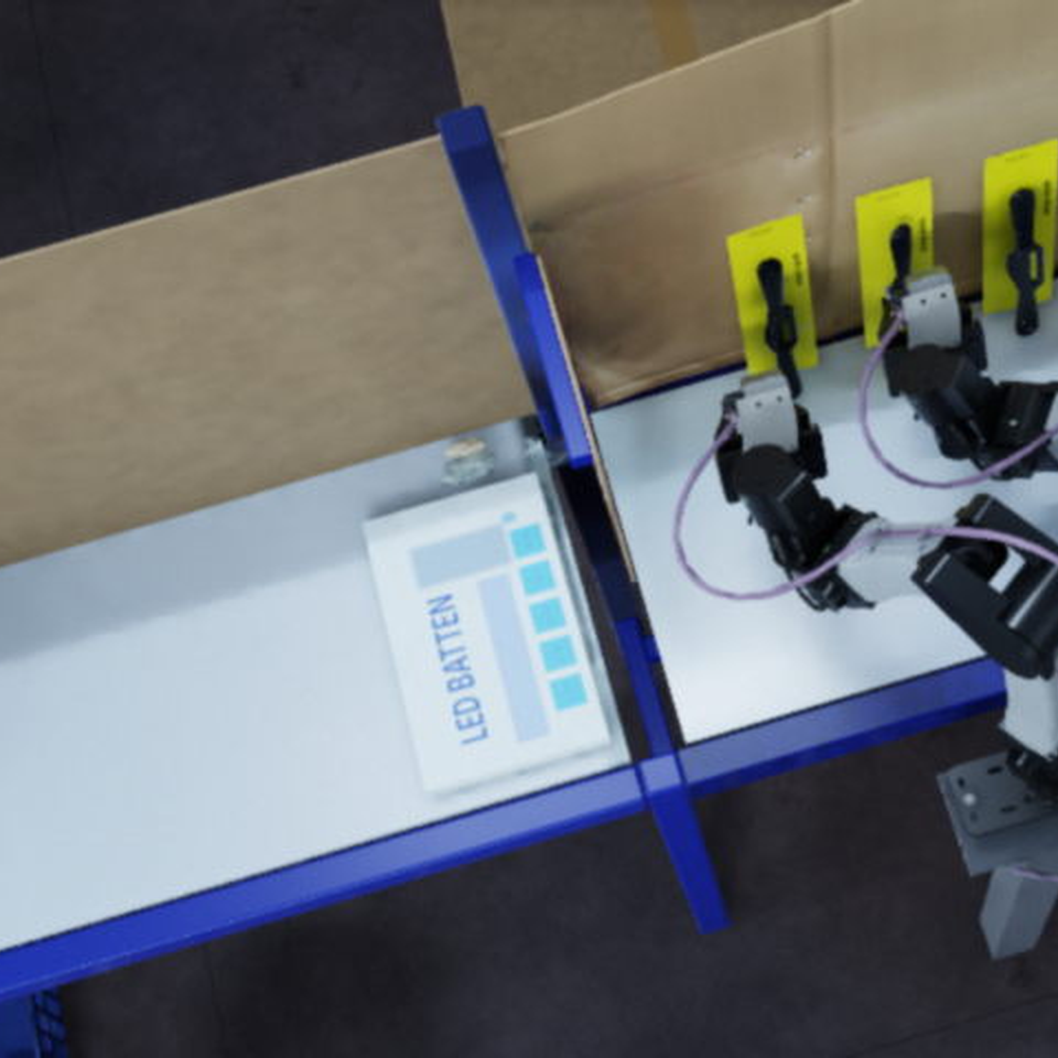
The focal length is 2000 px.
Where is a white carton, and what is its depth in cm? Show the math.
Position in the image: (466, 629)
Endpoints: (394, 658), (574, 608)
Apparent size = √((574 - 394)² + (658 - 608)²) = 187 px
Real size ≈ 18.9 cm
Distance = focal length · real size / apparent size = 2000 · 18.9 / 187 = 202.1 cm
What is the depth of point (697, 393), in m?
2.141
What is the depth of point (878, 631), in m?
2.027
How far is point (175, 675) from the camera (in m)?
2.064
